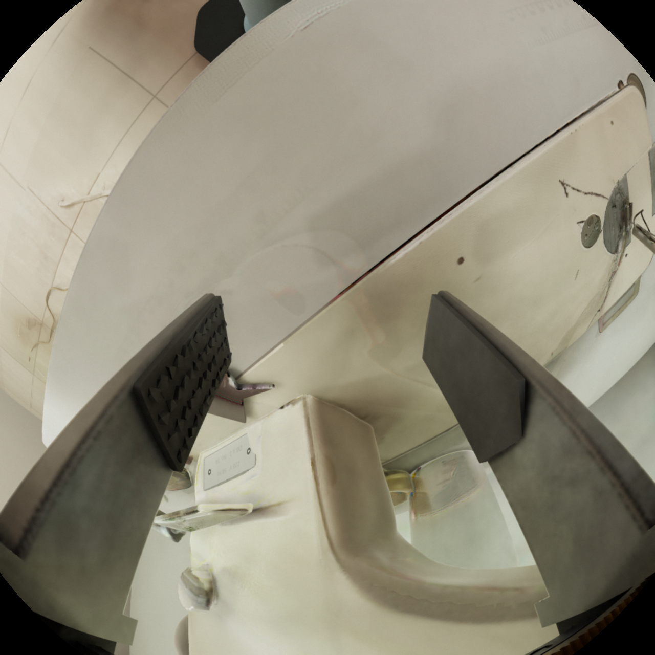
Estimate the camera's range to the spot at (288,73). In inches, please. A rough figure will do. 3 in
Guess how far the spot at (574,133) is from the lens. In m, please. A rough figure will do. 0.08 m
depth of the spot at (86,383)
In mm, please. 154 mm
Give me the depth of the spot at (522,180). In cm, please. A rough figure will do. 10 cm
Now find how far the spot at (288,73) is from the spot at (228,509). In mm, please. 201 mm
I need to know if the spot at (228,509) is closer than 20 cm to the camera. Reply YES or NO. YES
